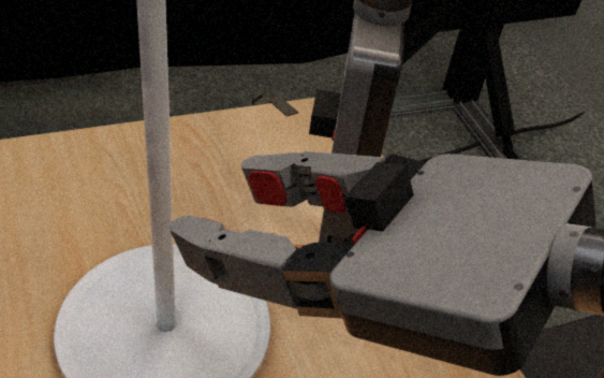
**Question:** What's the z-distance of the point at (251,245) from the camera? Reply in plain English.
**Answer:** Roughly 47.0 cm from the viewpoint.

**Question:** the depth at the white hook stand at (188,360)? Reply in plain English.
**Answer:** Close to 69.8 cm.

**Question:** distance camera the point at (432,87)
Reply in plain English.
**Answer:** The depth is 215.2 cm.

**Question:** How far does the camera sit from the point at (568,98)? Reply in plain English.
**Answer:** The camera is 219.3 cm from the point at (568,98).

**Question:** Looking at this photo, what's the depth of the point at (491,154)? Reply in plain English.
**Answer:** Depth: 193.2 cm.

